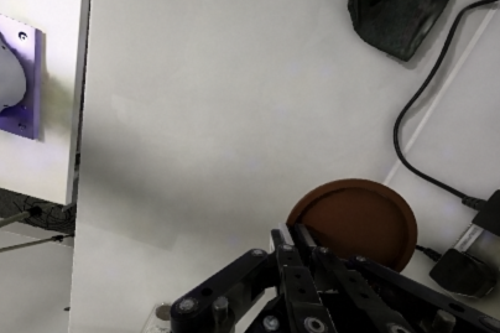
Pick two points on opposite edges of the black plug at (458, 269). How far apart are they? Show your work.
True size ≈ 5.0 cm
Edges: (452, 291), (465, 251)
Size in pixels = sqrt((465 - 452)^2 + (291 - 251)^2) = 42 px
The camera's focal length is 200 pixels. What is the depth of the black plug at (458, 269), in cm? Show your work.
Depth = focal length * true size / size in pixels = 200 * 5.0 / 42 = 23.8 cm
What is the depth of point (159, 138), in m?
0.359
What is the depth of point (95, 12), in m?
0.294
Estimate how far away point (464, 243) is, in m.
0.257
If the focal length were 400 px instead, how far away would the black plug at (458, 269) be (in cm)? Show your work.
Depth = focal length * true size / size in pixels = 400 * 5.0 / 42 = 47.6 cm
